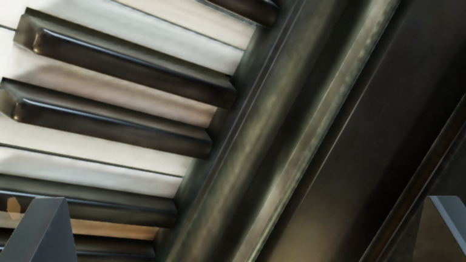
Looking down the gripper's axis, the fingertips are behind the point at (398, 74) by 2.0 inches.
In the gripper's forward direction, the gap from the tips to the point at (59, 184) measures 3.0 inches.
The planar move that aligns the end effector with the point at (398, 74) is 2.1 inches right and 0.6 inches up.
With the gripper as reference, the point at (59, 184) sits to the left.
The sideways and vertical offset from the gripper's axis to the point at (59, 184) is 3.2 inches left and 1.8 inches down.
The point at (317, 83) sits 3.4 inches from the gripper's fingertips.
